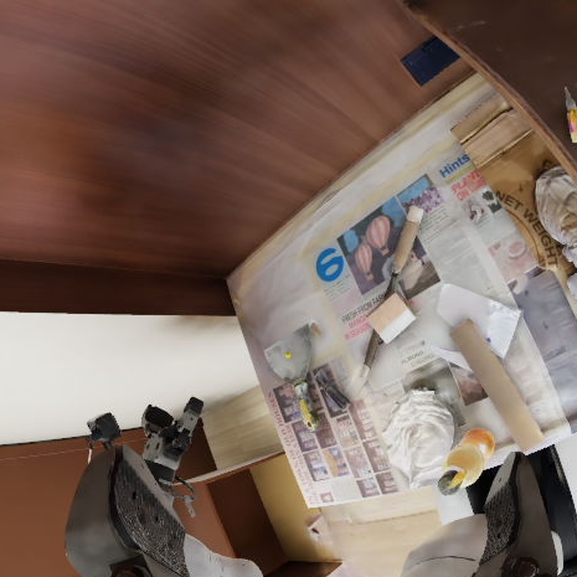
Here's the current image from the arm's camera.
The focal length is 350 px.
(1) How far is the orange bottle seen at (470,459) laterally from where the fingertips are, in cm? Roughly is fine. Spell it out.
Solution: Right twenty centimetres
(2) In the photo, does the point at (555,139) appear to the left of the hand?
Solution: No
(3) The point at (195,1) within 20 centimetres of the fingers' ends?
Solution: No
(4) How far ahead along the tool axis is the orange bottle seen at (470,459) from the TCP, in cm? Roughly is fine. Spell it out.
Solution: Fourteen centimetres
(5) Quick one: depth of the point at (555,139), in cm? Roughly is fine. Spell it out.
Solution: Twenty-four centimetres
